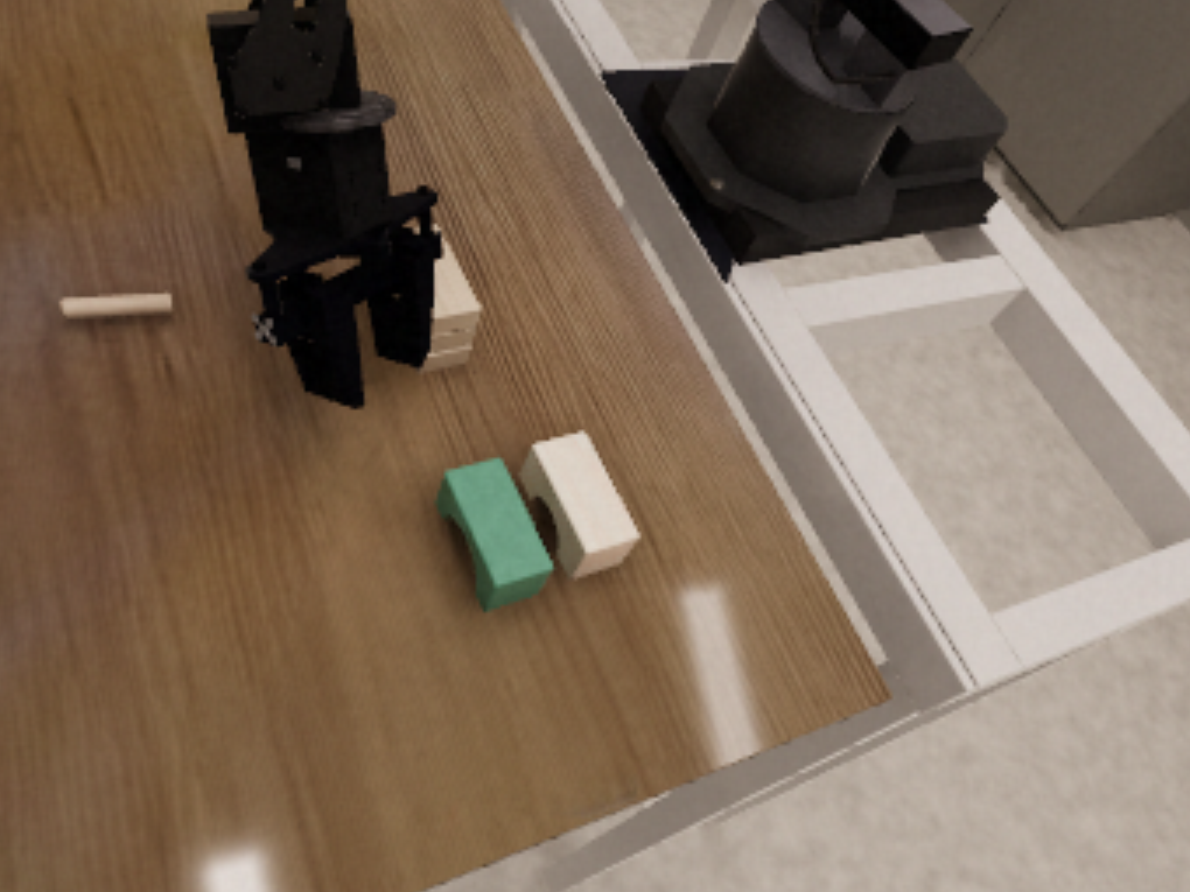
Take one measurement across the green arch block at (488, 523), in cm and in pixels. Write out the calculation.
True size ~ 6.4 cm
Opposite edges: (463, 465), (522, 598)
Size in the image = sqrt((522 - 463)**2 + (598 - 465)**2) = 145 px
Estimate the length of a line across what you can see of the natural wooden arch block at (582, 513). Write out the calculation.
True size ~ 6.5 cm
Opposite edges: (546, 440), (608, 565)
Size in the image = sqrt((608 - 546)**2 + (565 - 440)**2) = 140 px
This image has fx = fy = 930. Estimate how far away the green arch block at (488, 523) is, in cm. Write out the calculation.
Distance = focal length * true size / size in the image = 930 * 6.4 / 145 = 41.0 cm
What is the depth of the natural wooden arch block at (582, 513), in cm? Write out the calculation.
Distance = focal length * true size / size in the image = 930 * 6.5 / 140 = 43.2 cm
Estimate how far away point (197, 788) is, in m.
0.344
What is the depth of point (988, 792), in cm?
128.5
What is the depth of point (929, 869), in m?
1.205
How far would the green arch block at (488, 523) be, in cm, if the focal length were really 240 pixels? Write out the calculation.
Distance = focal length * true size / size in the image = 240 * 6.4 / 145 = 10.6 cm
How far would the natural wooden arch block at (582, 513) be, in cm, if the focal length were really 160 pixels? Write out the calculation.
Distance = focal length * true size / size in the image = 160 * 6.5 / 140 = 7.4 cm
